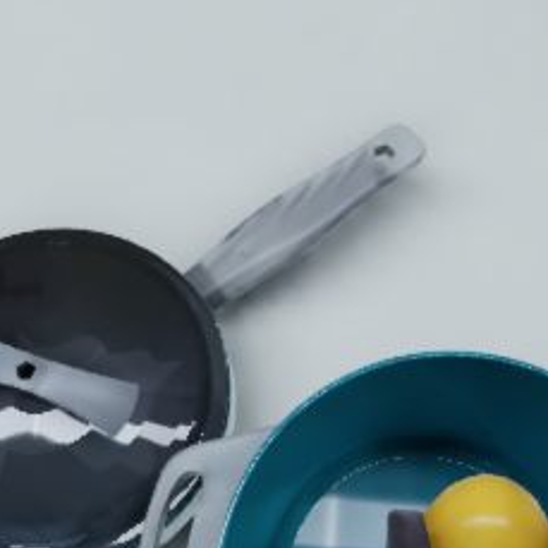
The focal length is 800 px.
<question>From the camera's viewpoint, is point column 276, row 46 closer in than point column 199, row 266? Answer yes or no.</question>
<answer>no</answer>
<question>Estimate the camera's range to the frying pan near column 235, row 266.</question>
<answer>27.3 cm</answer>
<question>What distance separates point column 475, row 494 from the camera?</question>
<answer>14.1 cm</answer>
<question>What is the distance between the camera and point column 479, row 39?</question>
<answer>33.4 cm</answer>
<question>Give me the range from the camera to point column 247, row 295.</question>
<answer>29.4 cm</answer>
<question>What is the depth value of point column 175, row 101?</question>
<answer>33.0 cm</answer>
